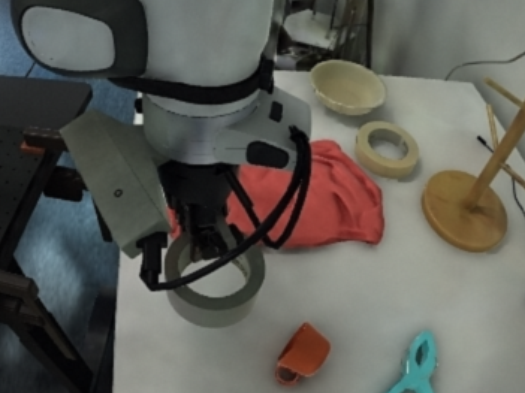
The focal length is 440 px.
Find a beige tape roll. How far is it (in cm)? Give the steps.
Location: (371, 130)
Edge pixels: (357, 136), (414, 164)
Size in the image = √((414 − 357)² + (164 − 136)²) = 64 px
Real size ≈ 10.7 cm
Distance from the camera = focal length × real size ÷ size in the image = 440 × 10.7 ÷ 64 = 73.6 cm
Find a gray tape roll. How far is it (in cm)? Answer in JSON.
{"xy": [207, 314], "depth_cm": 40.9}
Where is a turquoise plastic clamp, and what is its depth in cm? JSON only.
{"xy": [421, 377], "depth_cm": 45.5}
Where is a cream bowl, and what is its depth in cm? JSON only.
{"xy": [349, 88], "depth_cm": 85.4}
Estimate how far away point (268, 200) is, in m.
0.615
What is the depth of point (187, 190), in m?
0.350
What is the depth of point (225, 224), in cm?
38.3
